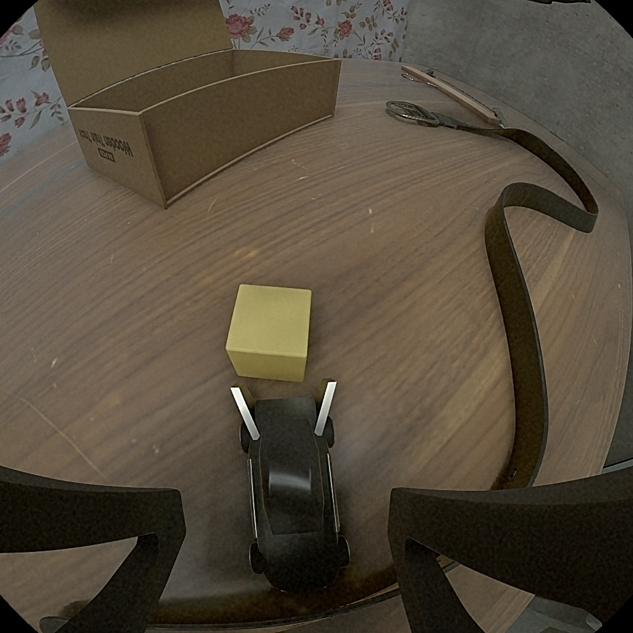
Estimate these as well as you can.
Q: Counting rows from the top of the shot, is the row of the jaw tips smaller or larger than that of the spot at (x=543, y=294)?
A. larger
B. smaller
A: A. larger
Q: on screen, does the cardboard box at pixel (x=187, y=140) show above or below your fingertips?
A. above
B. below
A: A. above
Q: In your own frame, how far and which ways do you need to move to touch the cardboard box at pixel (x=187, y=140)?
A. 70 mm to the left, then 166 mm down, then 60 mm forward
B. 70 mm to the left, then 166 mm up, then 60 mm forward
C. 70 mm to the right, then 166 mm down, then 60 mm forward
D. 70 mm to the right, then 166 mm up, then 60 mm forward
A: B. 70 mm to the left, then 166 mm up, then 60 mm forward
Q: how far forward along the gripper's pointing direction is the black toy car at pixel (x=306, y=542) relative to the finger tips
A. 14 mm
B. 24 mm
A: A. 14 mm
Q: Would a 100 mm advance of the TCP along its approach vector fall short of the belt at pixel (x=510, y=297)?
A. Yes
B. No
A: B. No
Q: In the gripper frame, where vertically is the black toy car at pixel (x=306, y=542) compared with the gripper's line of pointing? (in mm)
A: 18 mm down
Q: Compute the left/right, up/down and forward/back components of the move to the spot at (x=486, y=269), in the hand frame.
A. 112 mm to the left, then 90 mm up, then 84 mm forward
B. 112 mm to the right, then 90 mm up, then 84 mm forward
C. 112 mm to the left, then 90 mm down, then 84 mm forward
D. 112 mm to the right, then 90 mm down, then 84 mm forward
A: B. 112 mm to the right, then 90 mm up, then 84 mm forward
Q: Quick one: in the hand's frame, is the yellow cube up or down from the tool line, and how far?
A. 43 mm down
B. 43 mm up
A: B. 43 mm up
